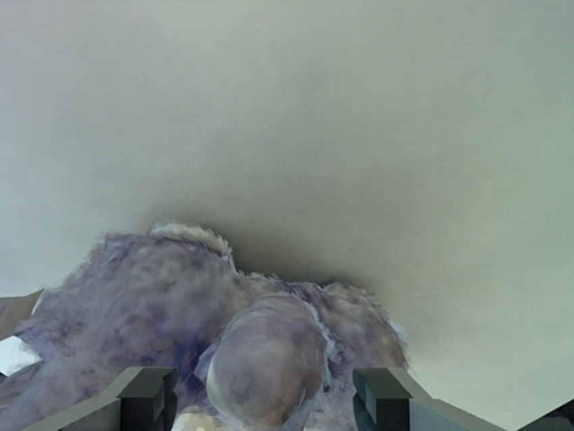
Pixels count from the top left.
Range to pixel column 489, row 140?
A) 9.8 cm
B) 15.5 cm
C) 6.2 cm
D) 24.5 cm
B)
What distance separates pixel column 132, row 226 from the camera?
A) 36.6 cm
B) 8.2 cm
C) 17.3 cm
C)
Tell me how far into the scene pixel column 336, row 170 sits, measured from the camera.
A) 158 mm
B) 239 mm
A)
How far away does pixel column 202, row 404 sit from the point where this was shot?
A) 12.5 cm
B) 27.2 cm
A)
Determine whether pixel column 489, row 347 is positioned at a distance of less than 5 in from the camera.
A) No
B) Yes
A)
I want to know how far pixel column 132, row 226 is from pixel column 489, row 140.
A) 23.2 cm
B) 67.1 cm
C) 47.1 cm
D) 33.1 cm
A)
